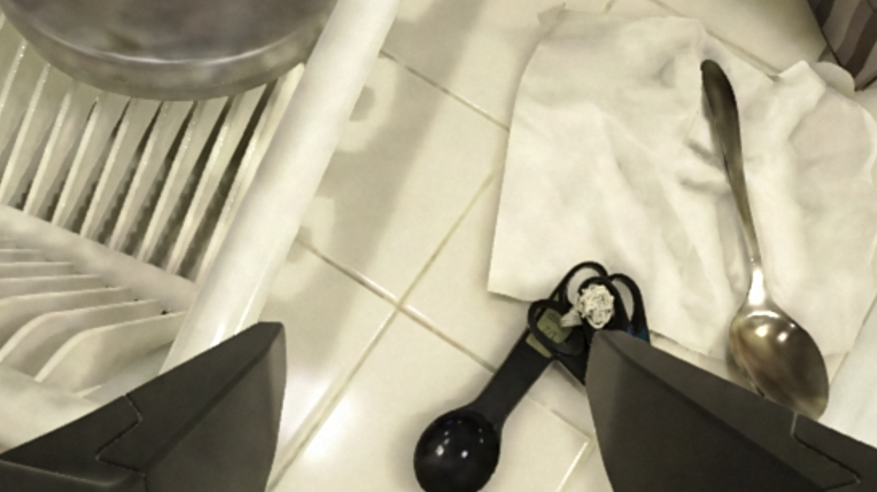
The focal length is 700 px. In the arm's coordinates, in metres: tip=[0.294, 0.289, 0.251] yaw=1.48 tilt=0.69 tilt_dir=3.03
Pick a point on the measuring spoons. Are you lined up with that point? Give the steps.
Measuring spoons: at (454, 462)
Going straight down, the gripper lands at: (392, 446)
Offset right in the image ≈ 0.028 m
Offset up in the image ≈ -0.007 m
Image right, in the arm's axes = (cos(yaw), sin(yaw)) = (cos(1.48), sin(1.48)) = (0.091, 0.996)
Image up, in the arm's axes = (-sin(yaw), cos(yaw)) = (-0.996, 0.091)
Move = offset right × image right + offset up × image up = 0.028 × (0.091, 0.996) + (-0.007) × (-0.996, 0.091) = (0.010, 0.027) m
New position = tip + move = (0.294, 0.289) + (0.010, 0.027) = (0.304, 0.316) m
Length of the move = √(0.010² + 0.027²) = 0.029 m
Lined up (within 0.02 m)? 0.029 ≥ 0.02, so no
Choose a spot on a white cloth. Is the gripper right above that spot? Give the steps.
White cloth: at (586, 163)
Going straight down, the gripper lands at: (392, 446)
Offset right in the image ≈ 0.093 m
Offset up in the image ≈ 0.141 m
Image right, in the arm's axes = (cos(yaw), sin(yaw)) = (cos(1.48), sin(1.48)) = (0.091, 0.996)
Image up, in the arm's axes = (-sin(yaw), cos(yaw)) = (-0.996, 0.091)
Move = offset right × image right + offset up × image up = 0.093 × (0.091, 0.996) + 0.141 × (-0.996, 0.091) = (-0.132, 0.105) m
New position = tip + move = (0.294, 0.289) + (-0.132, 0.105) = (0.162, 0.394) m
Length of the move = √((-0.132)² + 0.105²) = 0.169 m
Lined up (within 0.02 m)? 0.169 ≥ 0.02, so no
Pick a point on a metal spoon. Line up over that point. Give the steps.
Metal spoon: at (768, 333)
Going straight down, the gripper lands at: (392, 446)
Offset right in the image ≈ 0.178 m
Offset up in the image ≈ 0.057 m
Image right, in the arm's axes = (cos(yaw), sin(yaw)) = (cos(1.48), sin(1.48)) = (0.091, 0.996)
Image up, in the arm's axes = (-sin(yaw), cos(yaw)) = (-0.996, 0.091)
Move = offset right × image right + offset up × image up = 0.178 × (0.091, 0.996) + 0.057 × (-0.996, 0.091) = (-0.041, 0.182) m
New position = tip + move = (0.294, 0.289) + (-0.041, 0.182) = (0.253, 0.471) m
Length of the move = √((-0.041)² + 0.182²) = 0.187 m
Lined up already (within 0.02 m)? 0.187 ≥ 0.02, so no
